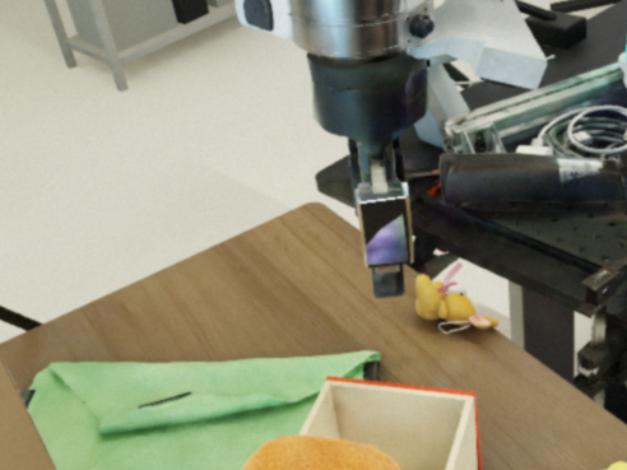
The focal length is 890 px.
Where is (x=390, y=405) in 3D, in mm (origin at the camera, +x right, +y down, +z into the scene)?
(57, 126, 652)

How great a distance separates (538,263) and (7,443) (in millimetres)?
515

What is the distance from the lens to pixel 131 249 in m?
2.371

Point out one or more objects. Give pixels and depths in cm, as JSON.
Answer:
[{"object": "orange plush toy", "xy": [454, 305], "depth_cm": 81.2}]

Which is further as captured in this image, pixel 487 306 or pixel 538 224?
pixel 487 306

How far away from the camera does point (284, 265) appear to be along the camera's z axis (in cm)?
96.3

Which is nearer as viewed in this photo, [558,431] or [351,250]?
[558,431]

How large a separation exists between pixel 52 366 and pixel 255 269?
0.770 ft

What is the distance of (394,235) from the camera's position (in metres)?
0.555

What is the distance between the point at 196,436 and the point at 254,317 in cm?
16.3

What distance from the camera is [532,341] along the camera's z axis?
1032mm

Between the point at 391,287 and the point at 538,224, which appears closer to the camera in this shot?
the point at 391,287

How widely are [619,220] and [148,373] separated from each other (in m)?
0.484

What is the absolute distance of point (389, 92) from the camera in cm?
53.9

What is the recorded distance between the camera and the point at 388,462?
489 mm

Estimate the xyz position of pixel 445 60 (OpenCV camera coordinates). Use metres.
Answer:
(0.148, -0.195, 1.002)

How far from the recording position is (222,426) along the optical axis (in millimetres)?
771

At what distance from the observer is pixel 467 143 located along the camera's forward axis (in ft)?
3.288
